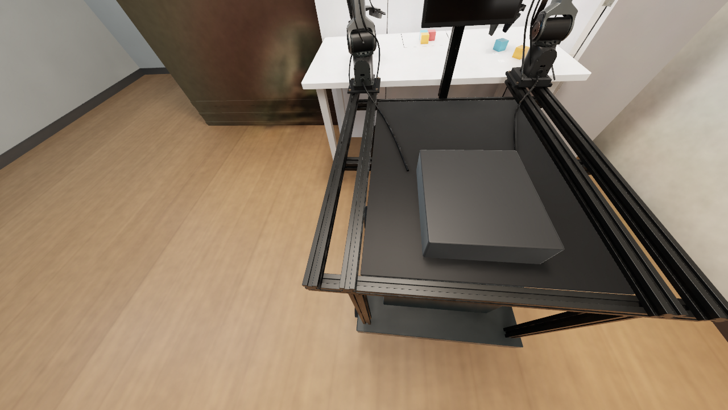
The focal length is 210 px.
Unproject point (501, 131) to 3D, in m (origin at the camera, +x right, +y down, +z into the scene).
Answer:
(0.433, -0.229, 0.668)

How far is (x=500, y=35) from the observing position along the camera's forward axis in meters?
1.143

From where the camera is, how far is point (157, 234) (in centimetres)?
144.0

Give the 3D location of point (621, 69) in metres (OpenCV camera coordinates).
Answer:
(1.184, -0.620, 0.976)

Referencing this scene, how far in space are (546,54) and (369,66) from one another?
0.575m

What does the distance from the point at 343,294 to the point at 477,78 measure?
118.7cm

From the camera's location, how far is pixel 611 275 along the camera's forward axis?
0.401 metres

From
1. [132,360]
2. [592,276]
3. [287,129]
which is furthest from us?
[287,129]

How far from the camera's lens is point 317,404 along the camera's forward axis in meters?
0.884

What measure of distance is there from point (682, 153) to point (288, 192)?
7.349 ft

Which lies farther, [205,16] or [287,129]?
[287,129]

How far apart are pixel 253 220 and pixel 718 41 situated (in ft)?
8.422

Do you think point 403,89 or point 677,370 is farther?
point 403,89

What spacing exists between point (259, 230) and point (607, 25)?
1.968m

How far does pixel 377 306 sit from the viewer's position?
33.84 inches

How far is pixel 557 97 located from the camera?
108.3 cm

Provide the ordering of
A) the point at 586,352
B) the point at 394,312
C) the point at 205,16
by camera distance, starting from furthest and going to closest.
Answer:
the point at 205,16, the point at 586,352, the point at 394,312

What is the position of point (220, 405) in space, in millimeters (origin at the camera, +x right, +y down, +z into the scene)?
(-606, 850, 902)

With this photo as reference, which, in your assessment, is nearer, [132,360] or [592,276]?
[592,276]

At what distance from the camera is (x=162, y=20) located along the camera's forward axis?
1.497 m

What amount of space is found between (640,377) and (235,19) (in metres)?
2.872

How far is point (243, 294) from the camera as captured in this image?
46.02 inches

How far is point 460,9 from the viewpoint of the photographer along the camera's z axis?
571mm
